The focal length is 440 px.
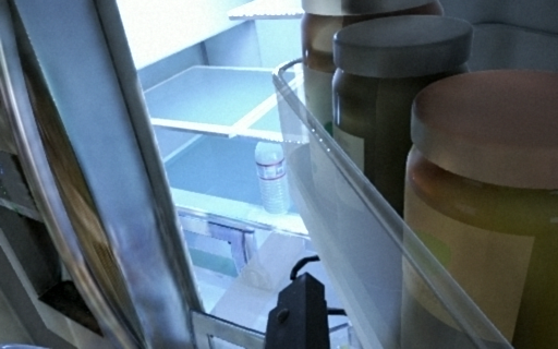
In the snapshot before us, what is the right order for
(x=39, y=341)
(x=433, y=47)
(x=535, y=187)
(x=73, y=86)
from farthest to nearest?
(x=39, y=341)
(x=73, y=86)
(x=433, y=47)
(x=535, y=187)

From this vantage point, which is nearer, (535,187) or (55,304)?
(535,187)

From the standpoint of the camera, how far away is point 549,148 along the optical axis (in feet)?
0.362

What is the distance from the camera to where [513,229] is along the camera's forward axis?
0.402 feet

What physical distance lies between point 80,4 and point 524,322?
1.985ft

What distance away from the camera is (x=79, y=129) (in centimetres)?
59.0

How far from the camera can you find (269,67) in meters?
1.270

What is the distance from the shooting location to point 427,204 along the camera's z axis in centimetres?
14.0

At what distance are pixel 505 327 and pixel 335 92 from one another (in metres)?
0.116

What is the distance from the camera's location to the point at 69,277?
3.343ft

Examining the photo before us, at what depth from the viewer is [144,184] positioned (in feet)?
2.341

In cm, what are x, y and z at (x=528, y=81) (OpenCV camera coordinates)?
(8.6, -3.2, 15.0)

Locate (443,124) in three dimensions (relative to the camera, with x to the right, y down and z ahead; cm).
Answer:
(4.8, -1.5, 12.8)

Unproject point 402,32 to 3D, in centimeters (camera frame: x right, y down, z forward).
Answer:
(5.4, -6.2, 18.9)

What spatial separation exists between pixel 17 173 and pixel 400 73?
71.3 centimetres

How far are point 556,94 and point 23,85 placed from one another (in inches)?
22.16

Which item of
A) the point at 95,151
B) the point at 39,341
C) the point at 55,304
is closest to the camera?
the point at 95,151

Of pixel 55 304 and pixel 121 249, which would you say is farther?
pixel 55 304

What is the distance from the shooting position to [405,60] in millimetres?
169

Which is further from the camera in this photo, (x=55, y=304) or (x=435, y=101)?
(x=55, y=304)

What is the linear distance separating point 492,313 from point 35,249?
1.038 m

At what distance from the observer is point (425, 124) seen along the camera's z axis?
0.435 ft

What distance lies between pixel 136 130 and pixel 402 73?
583 mm
